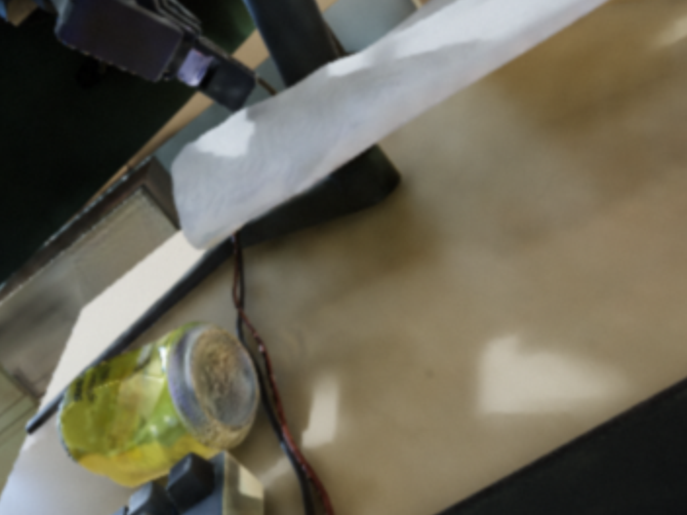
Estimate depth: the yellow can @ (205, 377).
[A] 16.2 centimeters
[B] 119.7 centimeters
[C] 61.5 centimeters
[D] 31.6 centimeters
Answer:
D
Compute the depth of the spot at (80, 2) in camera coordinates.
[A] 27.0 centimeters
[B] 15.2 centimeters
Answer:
A
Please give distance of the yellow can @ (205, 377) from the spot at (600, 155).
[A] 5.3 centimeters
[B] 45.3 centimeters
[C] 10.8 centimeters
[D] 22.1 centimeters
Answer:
D
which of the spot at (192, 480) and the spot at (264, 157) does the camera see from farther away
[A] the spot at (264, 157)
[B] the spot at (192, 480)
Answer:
A
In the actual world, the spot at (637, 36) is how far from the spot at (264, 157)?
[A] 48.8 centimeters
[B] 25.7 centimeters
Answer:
B
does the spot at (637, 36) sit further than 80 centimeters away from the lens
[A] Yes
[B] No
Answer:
B
